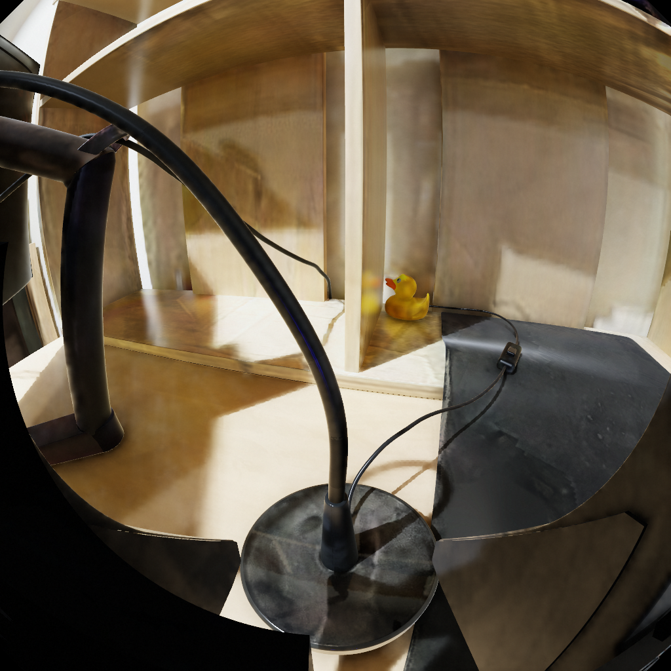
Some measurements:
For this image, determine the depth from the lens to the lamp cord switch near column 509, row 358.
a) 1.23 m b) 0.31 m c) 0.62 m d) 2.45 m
b)
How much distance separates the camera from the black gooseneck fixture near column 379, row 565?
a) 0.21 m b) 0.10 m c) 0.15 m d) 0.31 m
c)
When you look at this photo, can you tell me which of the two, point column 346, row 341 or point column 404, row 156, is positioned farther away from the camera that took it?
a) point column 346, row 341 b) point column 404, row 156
b)
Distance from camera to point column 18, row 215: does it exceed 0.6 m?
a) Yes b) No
b)
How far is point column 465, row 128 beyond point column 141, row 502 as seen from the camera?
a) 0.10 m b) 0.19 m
b)
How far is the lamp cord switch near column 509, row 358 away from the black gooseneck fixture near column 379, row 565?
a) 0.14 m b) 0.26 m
b)
